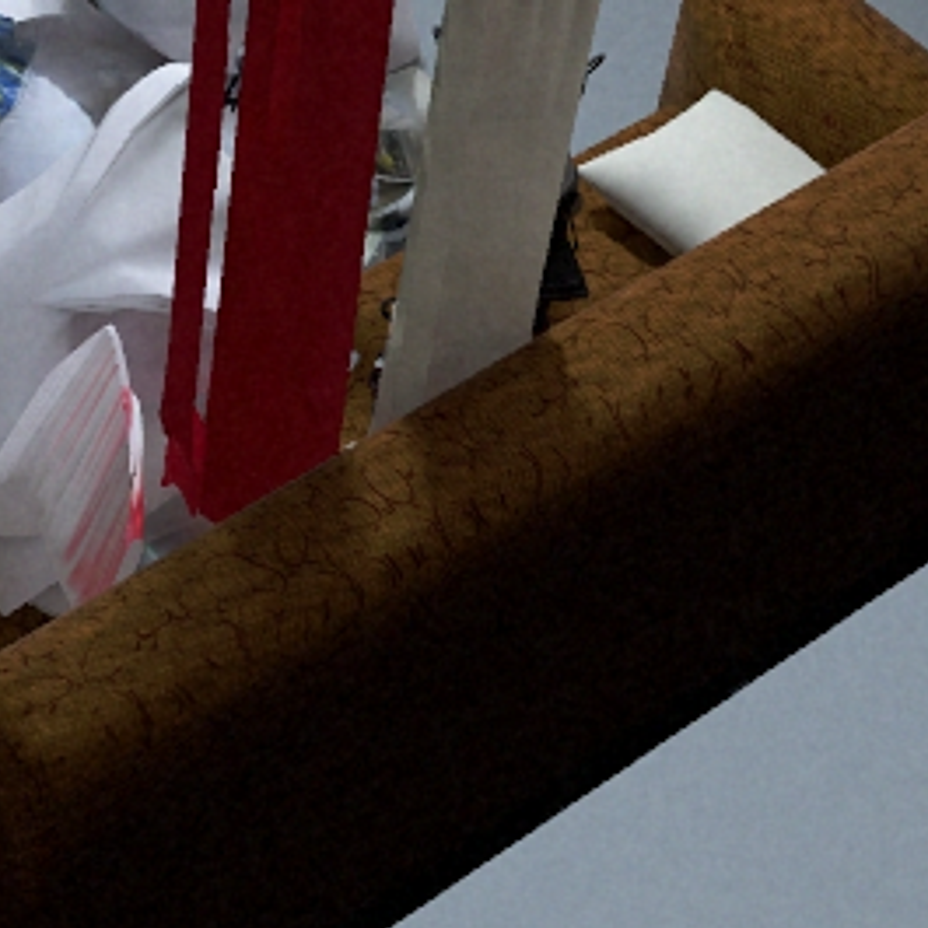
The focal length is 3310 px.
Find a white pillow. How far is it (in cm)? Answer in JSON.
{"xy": [40, 471], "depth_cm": 413.4}
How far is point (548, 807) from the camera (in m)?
4.584
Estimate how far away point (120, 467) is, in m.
4.109
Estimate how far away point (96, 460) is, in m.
4.109
